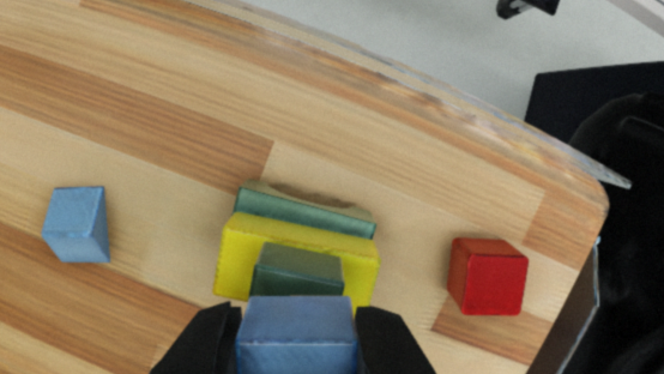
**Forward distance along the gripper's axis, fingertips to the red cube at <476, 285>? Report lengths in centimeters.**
8.0

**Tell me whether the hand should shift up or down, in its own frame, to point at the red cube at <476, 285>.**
down

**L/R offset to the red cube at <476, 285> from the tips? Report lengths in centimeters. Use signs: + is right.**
7.5

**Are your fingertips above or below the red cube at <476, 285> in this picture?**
below

